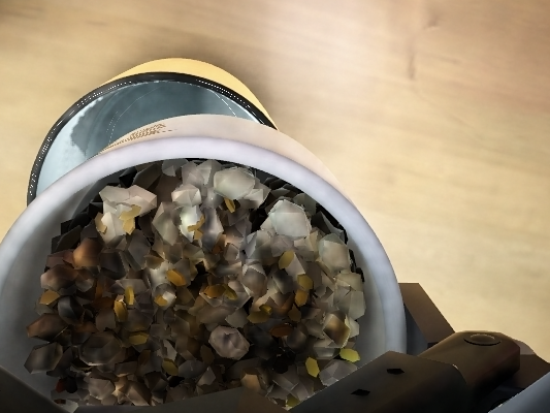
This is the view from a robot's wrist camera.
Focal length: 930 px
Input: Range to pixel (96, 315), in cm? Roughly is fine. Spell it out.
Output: eighteen centimetres
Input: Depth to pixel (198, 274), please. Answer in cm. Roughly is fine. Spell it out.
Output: nineteen centimetres
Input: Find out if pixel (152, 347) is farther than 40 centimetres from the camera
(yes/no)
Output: no
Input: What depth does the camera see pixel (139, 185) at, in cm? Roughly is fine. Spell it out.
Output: eighteen centimetres
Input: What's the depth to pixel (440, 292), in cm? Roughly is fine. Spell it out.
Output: thirty-five centimetres
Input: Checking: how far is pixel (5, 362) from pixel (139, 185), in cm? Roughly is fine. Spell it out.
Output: four centimetres
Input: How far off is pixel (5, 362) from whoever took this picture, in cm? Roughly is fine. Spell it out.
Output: eighteen centimetres
